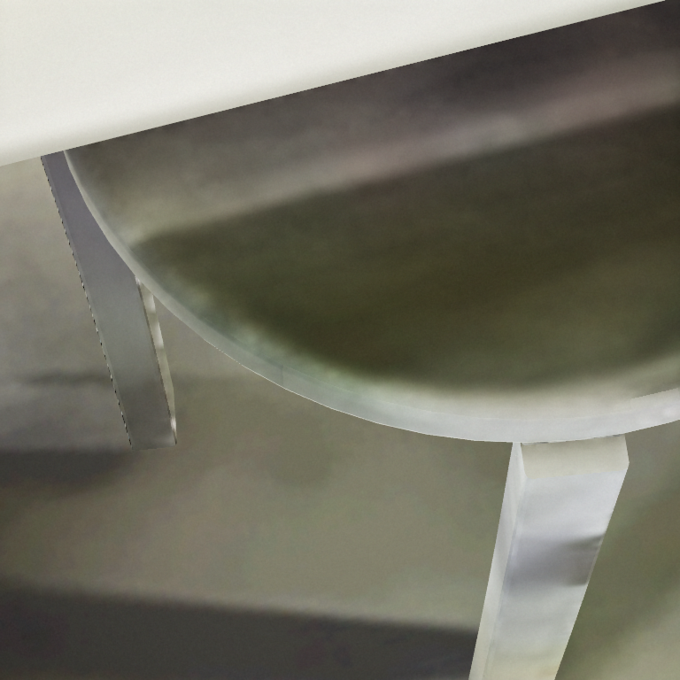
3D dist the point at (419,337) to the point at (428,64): 4 inches
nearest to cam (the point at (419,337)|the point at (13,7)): the point at (13,7)
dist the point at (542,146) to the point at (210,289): 5 inches
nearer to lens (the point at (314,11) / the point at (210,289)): the point at (314,11)
